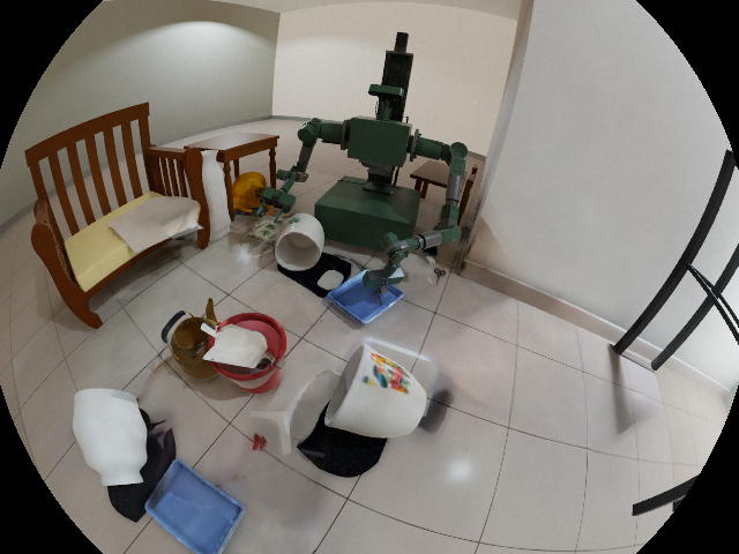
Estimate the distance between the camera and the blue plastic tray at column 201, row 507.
The z-distance from the camera to the blue plastic tray at column 201, row 507 is 16.2 in.
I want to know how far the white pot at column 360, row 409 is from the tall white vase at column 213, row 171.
Measured in 3D, the distance from the white pot at column 360, row 409 to the tall white vase at column 213, row 171 is 50.9 in.
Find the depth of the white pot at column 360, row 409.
The white pot at column 360, row 409 appears at a camera distance of 21.9 in.
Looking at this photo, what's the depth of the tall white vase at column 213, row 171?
Along the camera's viewing axis, the tall white vase at column 213, row 171 is 44.5 in out.
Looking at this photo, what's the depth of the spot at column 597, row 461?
The distance between the lens and the spot at column 597, row 461 is 22.6 in.
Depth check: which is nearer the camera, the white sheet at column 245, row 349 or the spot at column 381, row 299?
Between the white sheet at column 245, row 349 and the spot at column 381, row 299, the one more in the foreground is the white sheet at column 245, row 349.
